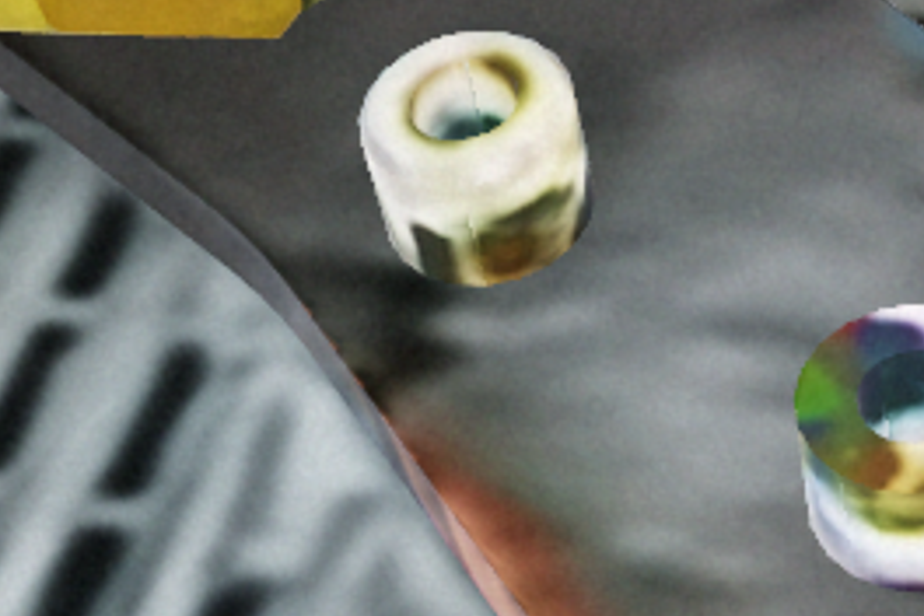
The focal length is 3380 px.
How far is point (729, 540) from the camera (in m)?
0.260
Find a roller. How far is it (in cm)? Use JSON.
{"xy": [498, 131], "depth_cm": 27.5}
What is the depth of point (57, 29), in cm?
26.7
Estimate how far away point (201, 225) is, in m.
0.300
